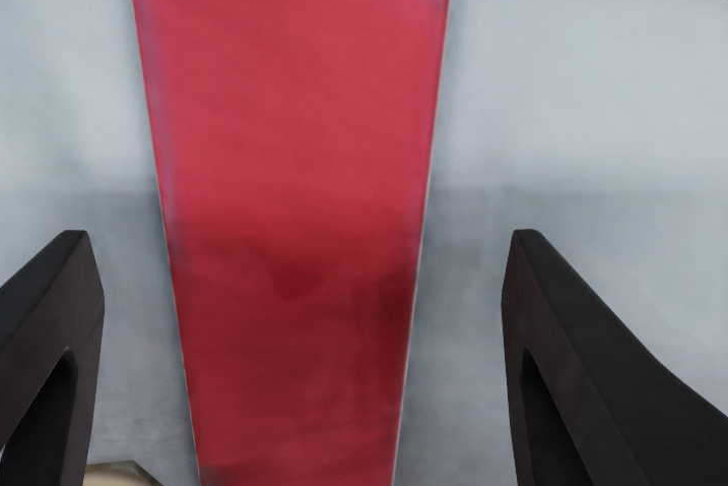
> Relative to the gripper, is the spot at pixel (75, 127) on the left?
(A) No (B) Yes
B
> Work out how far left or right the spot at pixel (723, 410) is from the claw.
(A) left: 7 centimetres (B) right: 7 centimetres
B
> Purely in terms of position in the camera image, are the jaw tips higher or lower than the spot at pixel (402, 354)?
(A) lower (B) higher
B
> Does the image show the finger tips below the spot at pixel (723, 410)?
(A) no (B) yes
A
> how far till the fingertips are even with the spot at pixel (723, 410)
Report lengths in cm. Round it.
1 centimetre
